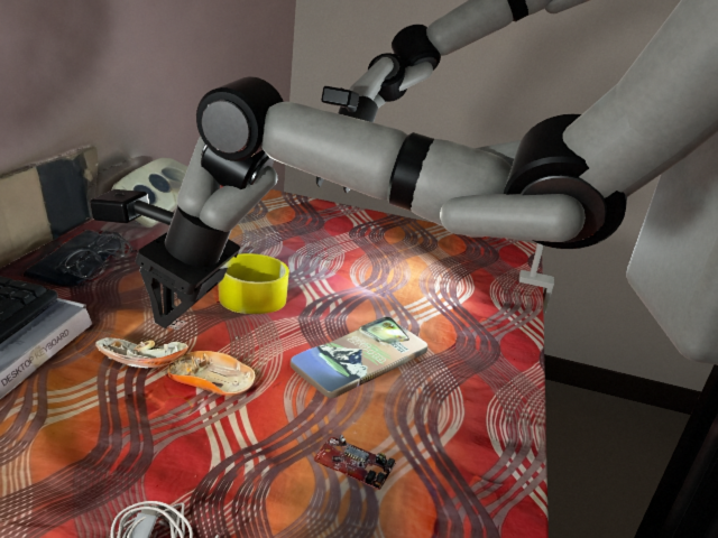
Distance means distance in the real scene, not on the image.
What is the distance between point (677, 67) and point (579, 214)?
0.369ft

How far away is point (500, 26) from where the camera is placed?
0.902 metres

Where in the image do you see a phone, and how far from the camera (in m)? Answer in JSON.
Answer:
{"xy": [377, 346], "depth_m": 0.752}

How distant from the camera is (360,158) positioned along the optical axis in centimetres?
49.2

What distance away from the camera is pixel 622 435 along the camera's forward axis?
1.832 metres

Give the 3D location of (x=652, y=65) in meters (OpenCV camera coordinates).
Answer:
(0.178, -0.124, 0.366)

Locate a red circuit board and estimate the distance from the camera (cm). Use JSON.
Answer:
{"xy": [348, 462], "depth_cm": 58.3}

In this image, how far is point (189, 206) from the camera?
0.570 metres

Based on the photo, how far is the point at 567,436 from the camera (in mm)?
1797

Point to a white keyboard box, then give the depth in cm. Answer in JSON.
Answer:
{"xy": [27, 351], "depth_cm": 64.7}

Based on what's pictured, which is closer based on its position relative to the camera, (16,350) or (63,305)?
(16,350)

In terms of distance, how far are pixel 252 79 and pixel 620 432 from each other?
172.3 cm

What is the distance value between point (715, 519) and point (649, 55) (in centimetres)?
53.0

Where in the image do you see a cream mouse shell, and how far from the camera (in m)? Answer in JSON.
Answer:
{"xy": [223, 373], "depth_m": 0.685}

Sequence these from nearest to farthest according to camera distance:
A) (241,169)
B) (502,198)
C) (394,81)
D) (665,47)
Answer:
(665,47), (502,198), (241,169), (394,81)

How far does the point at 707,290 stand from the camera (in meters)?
0.499

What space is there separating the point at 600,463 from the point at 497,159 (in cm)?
149.9

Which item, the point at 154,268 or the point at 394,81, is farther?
the point at 394,81

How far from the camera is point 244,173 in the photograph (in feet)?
1.846

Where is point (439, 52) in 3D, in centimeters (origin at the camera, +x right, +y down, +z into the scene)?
(12.3, -33.3, 92.3)

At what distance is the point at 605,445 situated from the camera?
5.844ft

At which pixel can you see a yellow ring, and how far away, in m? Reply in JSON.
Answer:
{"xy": [249, 285], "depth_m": 0.791}

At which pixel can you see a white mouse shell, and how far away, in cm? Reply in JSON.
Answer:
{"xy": [146, 360], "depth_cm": 65.6}
